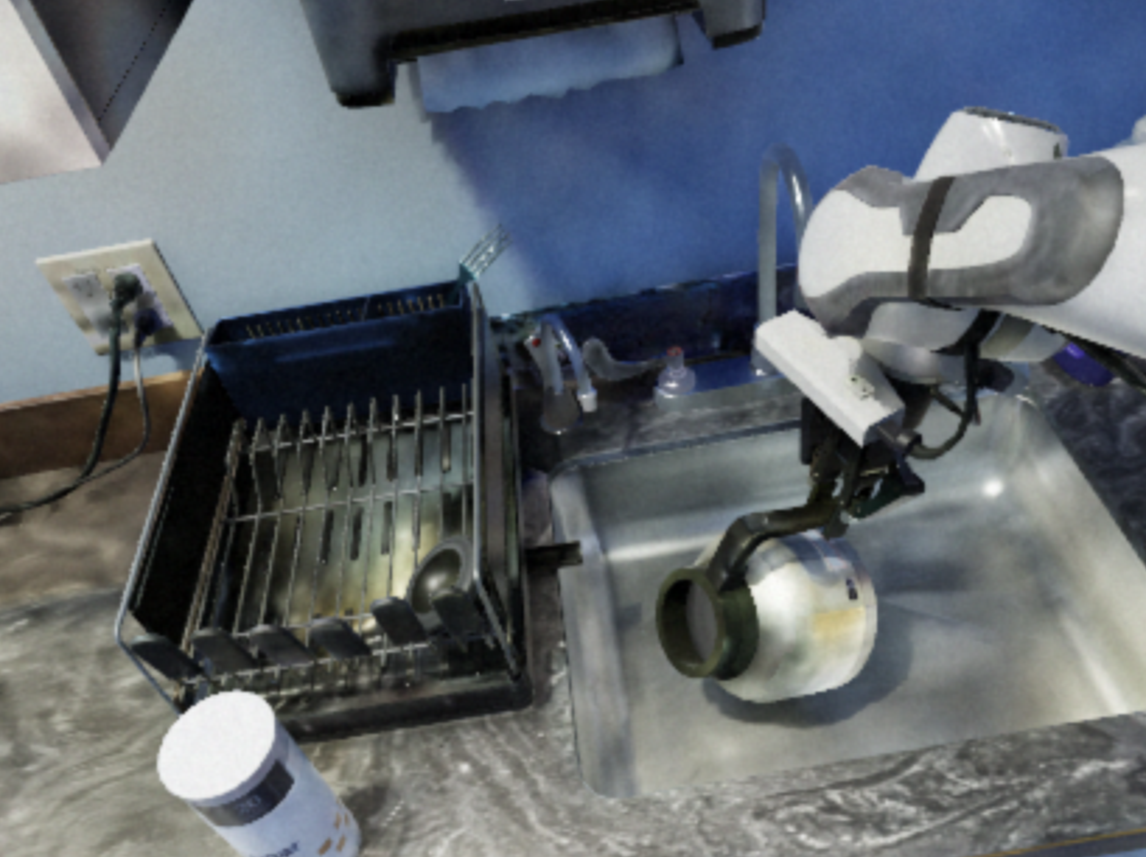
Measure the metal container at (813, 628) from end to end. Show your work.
Real size ~ 20.0 cm
Endpoints: (656, 628), (871, 585)
Apparent size = sqrt((871 - 656)**2 + (628 - 585)**2) = 219 px
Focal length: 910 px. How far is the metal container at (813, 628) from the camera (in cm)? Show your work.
Distance = focal length * real size / apparent size = 910 * 20.0 / 219 = 83.1 cm
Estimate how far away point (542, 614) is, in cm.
84.0
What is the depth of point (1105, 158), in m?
0.364
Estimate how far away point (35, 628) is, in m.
0.910
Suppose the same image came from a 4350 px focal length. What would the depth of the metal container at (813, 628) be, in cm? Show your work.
Distance = focal length * real size / apparent size = 4350 * 20.0 / 219 = 397.3 cm
